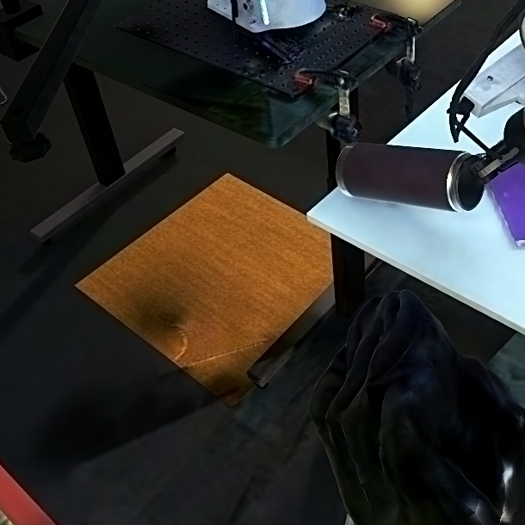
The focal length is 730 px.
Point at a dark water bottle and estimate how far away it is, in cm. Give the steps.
Position in the image: (366, 175)
Endpoints: (408, 205), (413, 146)
Apparent span = sqrt((413 - 408)^2 + (205 - 146)^2) = 59 px
Real span: about 8.5 cm
Distance from the camera = focal length * real span / apparent span = 730 * 8.5 / 59 = 105.2 cm
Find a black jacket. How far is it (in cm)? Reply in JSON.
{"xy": [405, 398], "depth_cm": 64.3}
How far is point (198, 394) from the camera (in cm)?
177.5
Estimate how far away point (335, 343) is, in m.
1.853
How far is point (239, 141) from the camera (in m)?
2.478
